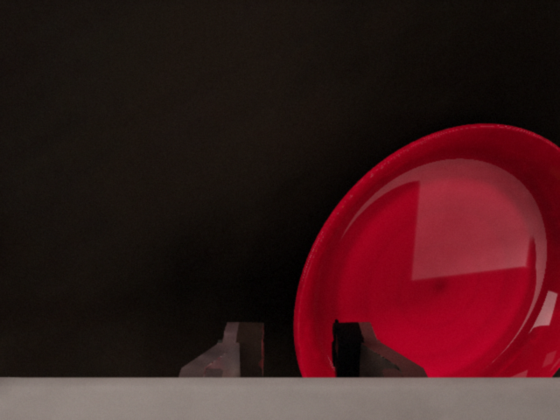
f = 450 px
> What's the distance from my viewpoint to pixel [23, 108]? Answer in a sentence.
The estimated depth of pixel [23, 108] from the camera is 0.181 meters.
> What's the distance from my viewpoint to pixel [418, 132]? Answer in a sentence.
The estimated depth of pixel [418, 132] from the camera is 0.231 meters.
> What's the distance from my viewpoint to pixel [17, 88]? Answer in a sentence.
The estimated depth of pixel [17, 88] from the camera is 0.178 meters.
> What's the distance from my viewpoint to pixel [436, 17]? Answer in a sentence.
The estimated depth of pixel [436, 17] from the camera is 0.217 meters.
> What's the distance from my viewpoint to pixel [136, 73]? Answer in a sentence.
The estimated depth of pixel [136, 73] from the camera is 0.188 meters.
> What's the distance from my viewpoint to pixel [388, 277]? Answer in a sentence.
The estimated depth of pixel [388, 277] from the camera is 0.246 meters.
